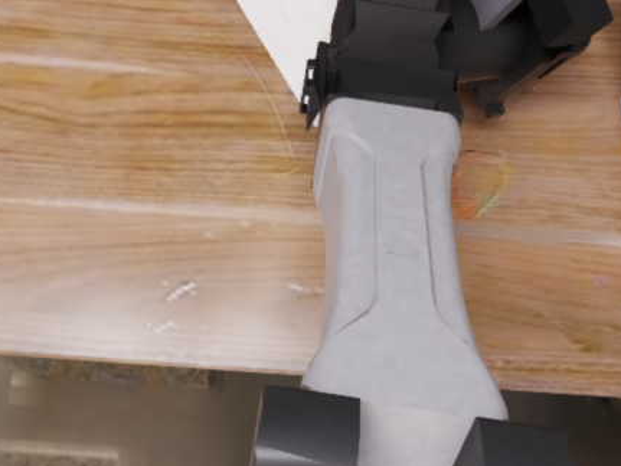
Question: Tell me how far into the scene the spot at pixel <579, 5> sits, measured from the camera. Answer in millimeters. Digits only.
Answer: 389

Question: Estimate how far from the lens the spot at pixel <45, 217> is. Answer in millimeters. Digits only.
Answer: 545

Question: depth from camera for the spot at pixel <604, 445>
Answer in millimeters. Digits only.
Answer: 1422

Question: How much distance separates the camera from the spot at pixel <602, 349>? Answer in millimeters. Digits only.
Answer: 560

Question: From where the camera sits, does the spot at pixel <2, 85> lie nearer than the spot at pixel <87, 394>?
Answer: Yes

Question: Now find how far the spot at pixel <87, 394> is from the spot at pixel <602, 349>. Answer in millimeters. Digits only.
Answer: 1037

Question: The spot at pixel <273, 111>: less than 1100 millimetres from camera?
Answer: Yes

